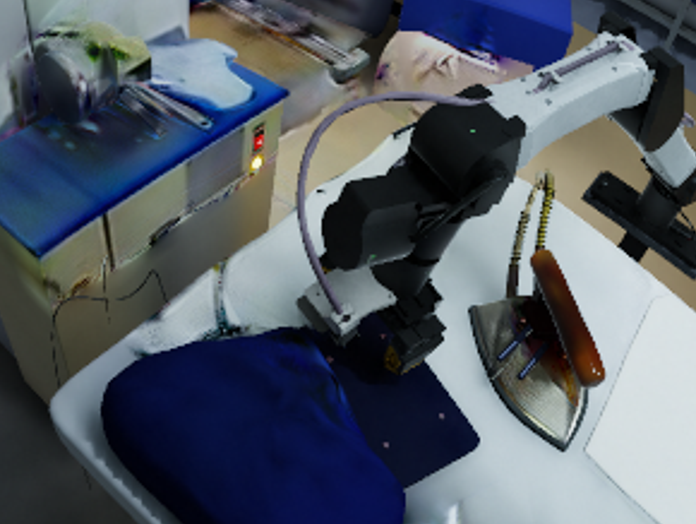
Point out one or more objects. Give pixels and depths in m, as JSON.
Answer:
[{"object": "silver steam iron", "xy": [529, 352], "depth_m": 0.707}, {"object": "blue topped cabinet", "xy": [116, 152], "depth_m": 1.011}, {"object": "flat white sheet", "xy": [687, 441], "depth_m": 0.724}]

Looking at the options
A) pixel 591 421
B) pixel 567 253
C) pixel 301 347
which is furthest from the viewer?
pixel 567 253

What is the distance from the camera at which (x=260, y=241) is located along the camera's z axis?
80.2cm

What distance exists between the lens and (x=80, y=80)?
0.906 metres

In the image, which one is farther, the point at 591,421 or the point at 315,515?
the point at 591,421

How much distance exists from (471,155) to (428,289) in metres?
0.184

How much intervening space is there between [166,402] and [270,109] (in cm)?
74.1

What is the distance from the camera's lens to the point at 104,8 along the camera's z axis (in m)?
1.067

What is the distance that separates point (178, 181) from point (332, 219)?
0.584 meters

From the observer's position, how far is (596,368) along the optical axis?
0.636 meters

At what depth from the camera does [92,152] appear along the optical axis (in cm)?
100.3

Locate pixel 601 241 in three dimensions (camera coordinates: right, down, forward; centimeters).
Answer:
(36.1, -3.1, 92.5)

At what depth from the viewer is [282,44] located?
8.168ft

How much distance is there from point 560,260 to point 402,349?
35.0 centimetres

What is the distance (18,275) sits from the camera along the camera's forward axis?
38.47 inches

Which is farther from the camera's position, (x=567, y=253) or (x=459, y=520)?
(x=567, y=253)

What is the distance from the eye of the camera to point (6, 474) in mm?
1239

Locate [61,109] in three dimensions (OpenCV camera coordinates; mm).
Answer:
(-433, -240, 962)
